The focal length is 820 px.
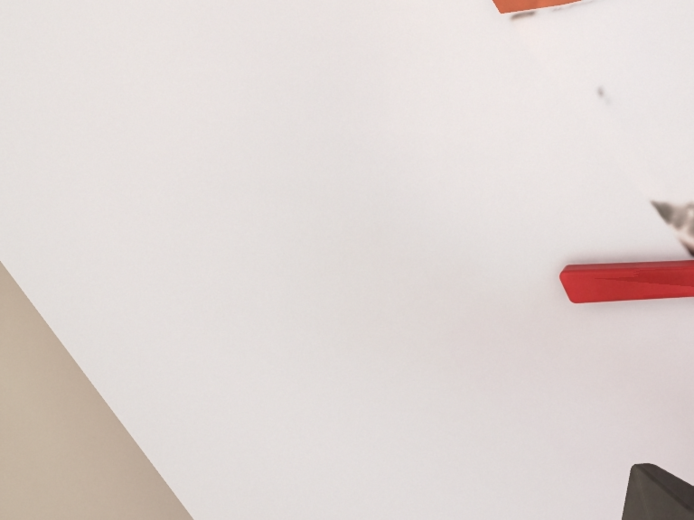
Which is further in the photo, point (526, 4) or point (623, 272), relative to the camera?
point (623, 272)

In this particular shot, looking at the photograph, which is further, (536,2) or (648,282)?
(648,282)

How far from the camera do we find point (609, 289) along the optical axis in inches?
12.61

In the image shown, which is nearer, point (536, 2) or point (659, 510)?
point (659, 510)

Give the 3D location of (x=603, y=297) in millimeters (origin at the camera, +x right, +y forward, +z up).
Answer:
(101, 324, -15)

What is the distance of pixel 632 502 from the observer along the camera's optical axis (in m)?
0.114

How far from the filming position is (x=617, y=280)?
317mm

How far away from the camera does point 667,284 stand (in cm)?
30.7

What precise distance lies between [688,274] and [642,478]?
21.1cm

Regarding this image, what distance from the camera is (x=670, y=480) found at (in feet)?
0.345

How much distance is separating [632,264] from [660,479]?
22.4 centimetres

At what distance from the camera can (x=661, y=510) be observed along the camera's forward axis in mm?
104

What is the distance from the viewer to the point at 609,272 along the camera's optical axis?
31.8 centimetres

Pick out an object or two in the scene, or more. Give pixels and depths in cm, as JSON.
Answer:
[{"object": "red bar", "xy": [671, 284], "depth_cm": 30.6}]

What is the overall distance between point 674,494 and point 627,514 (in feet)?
0.055

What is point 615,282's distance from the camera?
31.7 cm

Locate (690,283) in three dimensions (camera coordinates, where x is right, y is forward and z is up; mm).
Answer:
(127, 302, -9)
